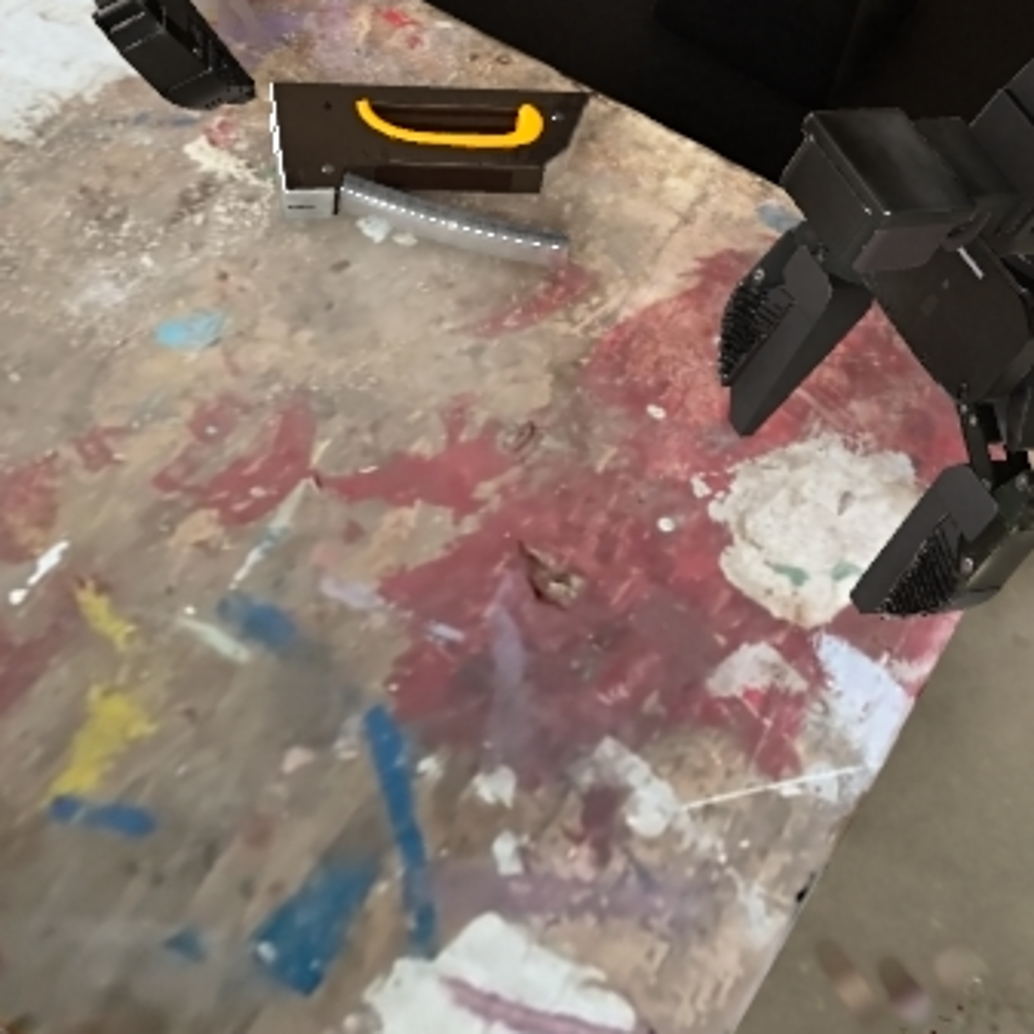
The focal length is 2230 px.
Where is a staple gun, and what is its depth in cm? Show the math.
Pixel: (381, 139)
Endpoints: (270, 142), (558, 178)
Span in the image = √((558 − 270)² + (178 − 142)²) = 290 px
Physical span ≈ 15.1 cm
Depth = focal length × physical span ÷ span in the image = 2230 × 15.1 ÷ 290 = 116.1 cm
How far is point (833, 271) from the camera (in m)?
0.861
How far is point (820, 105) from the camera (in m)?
1.585
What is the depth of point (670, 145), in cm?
121.5
